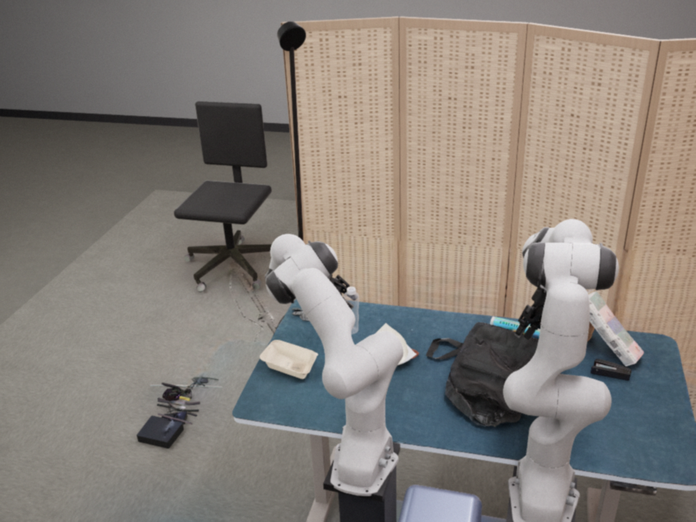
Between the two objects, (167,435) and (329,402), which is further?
(167,435)

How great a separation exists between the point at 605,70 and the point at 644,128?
23.6 centimetres

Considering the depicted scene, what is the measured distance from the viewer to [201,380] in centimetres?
358.4

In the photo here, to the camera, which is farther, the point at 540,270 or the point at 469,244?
the point at 469,244

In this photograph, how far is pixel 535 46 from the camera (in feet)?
8.43

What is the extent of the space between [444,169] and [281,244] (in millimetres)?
1117

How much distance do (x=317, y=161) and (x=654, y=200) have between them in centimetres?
132.0

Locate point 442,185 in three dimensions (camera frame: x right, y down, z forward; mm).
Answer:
(397, -315, 3000)

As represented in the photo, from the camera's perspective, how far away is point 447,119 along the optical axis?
9.349 feet

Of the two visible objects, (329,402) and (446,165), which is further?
(446,165)

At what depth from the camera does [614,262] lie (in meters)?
1.68

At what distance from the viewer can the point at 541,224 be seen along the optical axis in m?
2.86

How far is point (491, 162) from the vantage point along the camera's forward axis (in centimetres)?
286.3

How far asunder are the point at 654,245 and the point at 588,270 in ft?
3.71

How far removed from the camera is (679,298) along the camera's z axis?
2771mm

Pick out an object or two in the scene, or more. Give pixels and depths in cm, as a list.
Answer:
- beige container (276, 361): 249.8 cm
- black stapler (605, 366): 237.4 cm
- black stand (289, 32): 262.4 cm
- office chair (238, 209): 415.4 cm
- black case (160, 431): 322.9 cm

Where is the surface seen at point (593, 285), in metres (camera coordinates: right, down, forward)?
(0.581, 0.057, 1.693)

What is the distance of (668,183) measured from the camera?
252.4cm
